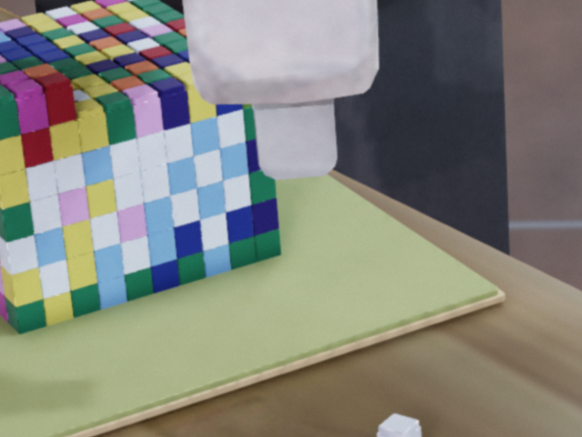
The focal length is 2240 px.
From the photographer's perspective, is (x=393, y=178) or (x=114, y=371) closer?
(x=114, y=371)

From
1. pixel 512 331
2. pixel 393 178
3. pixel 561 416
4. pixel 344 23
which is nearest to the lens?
pixel 344 23

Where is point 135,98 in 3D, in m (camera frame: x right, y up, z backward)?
(-0.041, 0.032, -0.594)

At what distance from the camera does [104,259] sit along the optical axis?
0.606 meters

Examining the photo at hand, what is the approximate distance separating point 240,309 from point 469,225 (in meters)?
0.383

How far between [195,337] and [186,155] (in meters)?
0.051

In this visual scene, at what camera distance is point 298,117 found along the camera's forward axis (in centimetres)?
50.2

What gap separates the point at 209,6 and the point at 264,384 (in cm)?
18.4

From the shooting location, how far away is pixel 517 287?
615 mm

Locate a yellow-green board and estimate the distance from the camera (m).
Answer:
(303, 309), 0.602 m

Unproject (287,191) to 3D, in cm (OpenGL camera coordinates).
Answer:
(-0.1, 0.8, -67.3)

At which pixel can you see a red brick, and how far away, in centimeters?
[58, 92], 58.2 centimeters

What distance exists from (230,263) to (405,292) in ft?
0.171

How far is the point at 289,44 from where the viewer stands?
0.413m

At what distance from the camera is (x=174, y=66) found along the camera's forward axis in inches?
24.09

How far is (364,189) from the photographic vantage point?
680 mm

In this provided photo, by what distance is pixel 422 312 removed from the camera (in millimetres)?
596

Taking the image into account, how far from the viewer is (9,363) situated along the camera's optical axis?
1.925 feet

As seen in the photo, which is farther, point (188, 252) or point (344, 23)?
point (188, 252)
